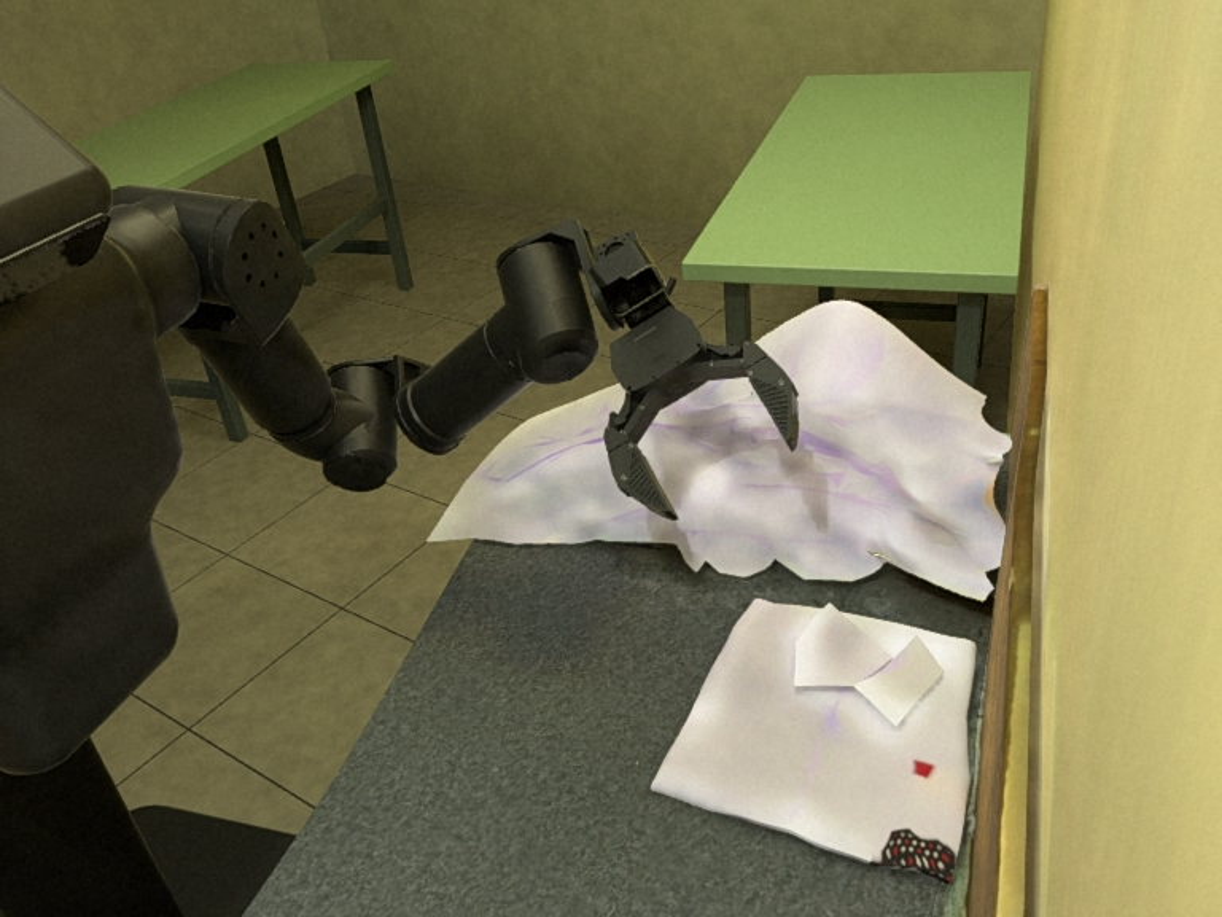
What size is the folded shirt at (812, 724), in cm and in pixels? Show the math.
Physical size ≈ 23.4 cm
Endpoints: (698, 695), (968, 765)
Size in the image = √((968 − 698)² + (765 − 695)²) = 279 px
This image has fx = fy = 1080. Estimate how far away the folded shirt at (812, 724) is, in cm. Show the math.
Distance from the camera = focal length × physical size / size in the image = 1080 × 23.4 / 279 = 90.6 cm
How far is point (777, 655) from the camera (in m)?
1.006
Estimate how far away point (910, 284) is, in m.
1.733
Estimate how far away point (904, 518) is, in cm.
107.3
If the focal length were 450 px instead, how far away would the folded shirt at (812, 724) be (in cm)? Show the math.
Distance from the camera = focal length × physical size / size in the image = 450 × 23.4 / 279 = 37.7 cm
